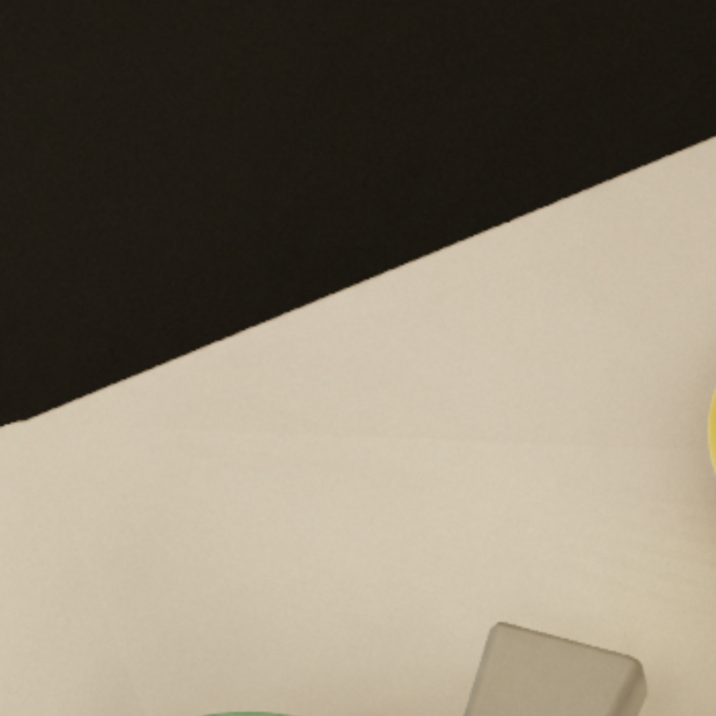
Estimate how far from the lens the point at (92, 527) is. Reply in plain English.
That's 0.60 meters.
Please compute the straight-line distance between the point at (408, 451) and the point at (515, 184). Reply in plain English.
~0.63 meters
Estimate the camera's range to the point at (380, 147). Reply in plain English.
It's roughly 1.23 meters from the lens.
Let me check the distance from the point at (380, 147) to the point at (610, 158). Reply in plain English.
I get 0.06 meters.
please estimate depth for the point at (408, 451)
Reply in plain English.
It's roughly 0.60 meters from the lens.
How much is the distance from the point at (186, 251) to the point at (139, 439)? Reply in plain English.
About 0.62 meters apart.
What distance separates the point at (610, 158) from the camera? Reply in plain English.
Close to 1.22 meters.
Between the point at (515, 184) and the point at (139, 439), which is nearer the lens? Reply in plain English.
The point at (139, 439) is the nearer one.
